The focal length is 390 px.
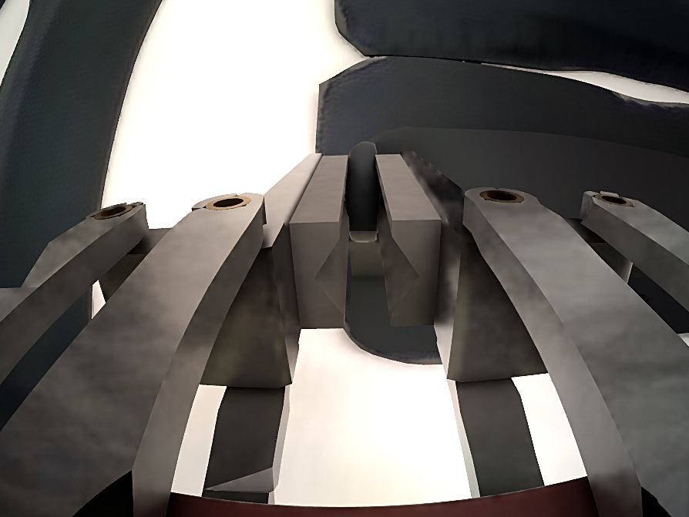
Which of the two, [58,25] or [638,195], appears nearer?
[638,195]

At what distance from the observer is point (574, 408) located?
1.8cm

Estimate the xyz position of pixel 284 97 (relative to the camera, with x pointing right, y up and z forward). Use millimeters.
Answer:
(-35, 91, 206)

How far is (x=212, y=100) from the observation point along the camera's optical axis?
20.8cm

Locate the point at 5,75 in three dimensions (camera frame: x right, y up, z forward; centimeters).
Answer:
(-26.0, 13.8, 19.5)

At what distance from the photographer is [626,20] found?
17.0 centimetres

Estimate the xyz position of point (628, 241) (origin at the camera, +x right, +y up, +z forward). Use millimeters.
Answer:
(33, 2, 37)

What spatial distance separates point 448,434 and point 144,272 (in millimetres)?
206

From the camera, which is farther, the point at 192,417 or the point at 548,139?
the point at 192,417

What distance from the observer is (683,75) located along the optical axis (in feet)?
0.593

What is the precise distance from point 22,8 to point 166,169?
268 millimetres

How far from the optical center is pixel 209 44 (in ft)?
0.689

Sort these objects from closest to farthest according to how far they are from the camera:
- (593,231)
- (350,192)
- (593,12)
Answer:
(593,231) < (350,192) < (593,12)

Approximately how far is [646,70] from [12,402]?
486mm

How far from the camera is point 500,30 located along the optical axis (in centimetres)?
18.1

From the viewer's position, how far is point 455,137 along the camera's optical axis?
13.1 cm

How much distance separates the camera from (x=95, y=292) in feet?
0.680

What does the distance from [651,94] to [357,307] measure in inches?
9.95

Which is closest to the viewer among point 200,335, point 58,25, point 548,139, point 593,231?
point 200,335

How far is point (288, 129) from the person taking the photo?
206mm

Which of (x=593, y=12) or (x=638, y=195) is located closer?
(x=638, y=195)

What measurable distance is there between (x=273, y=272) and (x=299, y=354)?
0.162 m

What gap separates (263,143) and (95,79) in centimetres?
12.8
